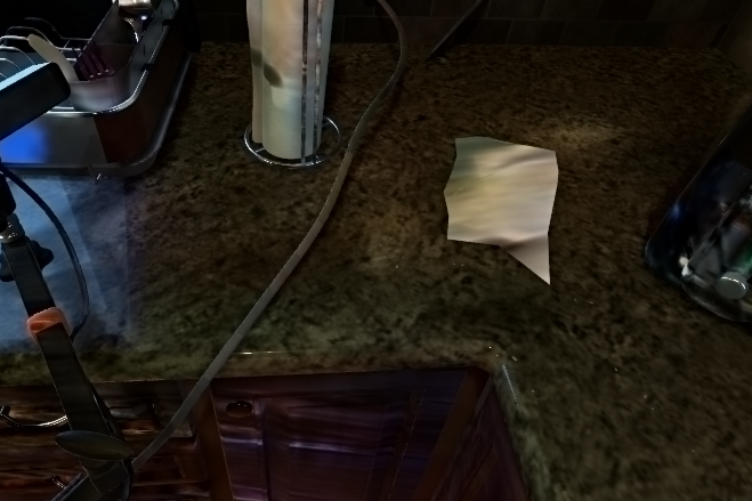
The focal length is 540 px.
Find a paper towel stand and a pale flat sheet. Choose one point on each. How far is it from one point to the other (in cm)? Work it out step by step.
Paper towel stand: at (301, 166), depth ≈ 70.9 cm
Pale flat sheet: at (514, 207), depth ≈ 66.1 cm
Difference across the image ≈ 26.7 cm
Depth difference = 70.9 − 66.1 = 4.8 cm
Total distance = √(difference across the image² + depth difference²) = √(26.7² + 4.8²) = 27.1 cm
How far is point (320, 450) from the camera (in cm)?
70.0
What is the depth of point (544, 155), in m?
0.735
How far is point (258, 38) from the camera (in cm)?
63.5
